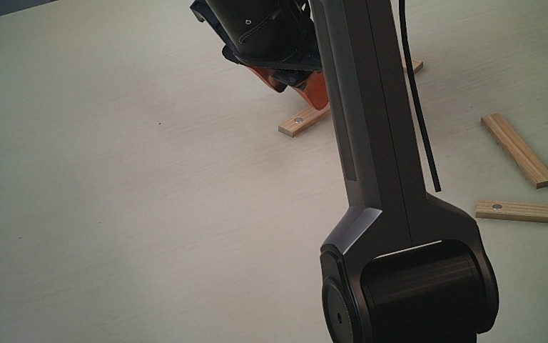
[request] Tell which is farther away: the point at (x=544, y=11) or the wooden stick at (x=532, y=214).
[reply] the point at (x=544, y=11)
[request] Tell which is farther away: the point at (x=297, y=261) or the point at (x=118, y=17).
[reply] the point at (x=118, y=17)
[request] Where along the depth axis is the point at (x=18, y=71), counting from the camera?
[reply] 1.68 metres
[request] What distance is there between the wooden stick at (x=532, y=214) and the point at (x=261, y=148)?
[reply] 0.24 metres
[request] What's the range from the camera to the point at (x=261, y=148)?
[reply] 1.56 metres
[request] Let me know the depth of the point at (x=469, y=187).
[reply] 1.50 metres
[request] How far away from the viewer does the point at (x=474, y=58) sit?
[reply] 1.67 metres
